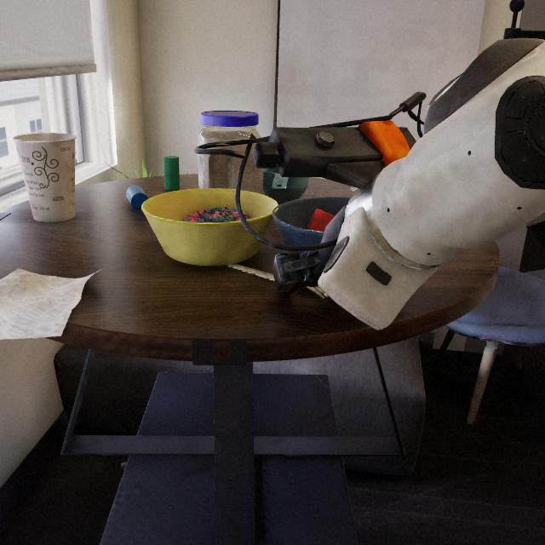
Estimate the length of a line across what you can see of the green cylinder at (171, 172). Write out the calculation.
Real size ≈ 6.3 cm
Endpoints: (171, 156), (171, 189)
Apparent size = 189 − 156 = 33 px
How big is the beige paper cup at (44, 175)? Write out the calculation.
Real size ≈ 14.4 cm
Endpoints: (44, 132), (44, 222)
Apparent size = 222 − 132 = 90 px
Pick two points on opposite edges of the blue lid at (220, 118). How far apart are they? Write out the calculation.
Real size ≈ 9.2 cm
Endpoints: (200, 118), (258, 118)
Apparent size = 258 − 200 = 58 px
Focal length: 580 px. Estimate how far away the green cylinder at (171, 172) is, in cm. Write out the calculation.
Distance = focal length × real size / apparent size = 580 × 6.3 / 33 = 110.7 cm
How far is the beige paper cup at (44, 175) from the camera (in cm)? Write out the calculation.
Distance = focal length × real size / apparent size = 580 × 14.4 / 90 = 92.8 cm
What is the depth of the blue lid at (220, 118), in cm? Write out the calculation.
Distance = focal length × real size / apparent size = 580 × 9.2 / 58 = 92.0 cm
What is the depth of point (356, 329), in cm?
56.1
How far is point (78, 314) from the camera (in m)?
0.579
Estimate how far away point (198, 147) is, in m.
0.496
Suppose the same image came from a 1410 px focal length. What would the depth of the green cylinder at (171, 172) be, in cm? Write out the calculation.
Distance = focal length × real size / apparent size = 1410 × 6.3 / 33 = 269.2 cm
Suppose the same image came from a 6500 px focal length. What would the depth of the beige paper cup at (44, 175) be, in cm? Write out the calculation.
Distance = focal length × real size / apparent size = 6500 × 14.4 / 90 = 1040.0 cm
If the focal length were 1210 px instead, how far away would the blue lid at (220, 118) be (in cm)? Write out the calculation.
Distance = focal length × real size / apparent size = 1210 × 9.2 / 58 = 191.9 cm
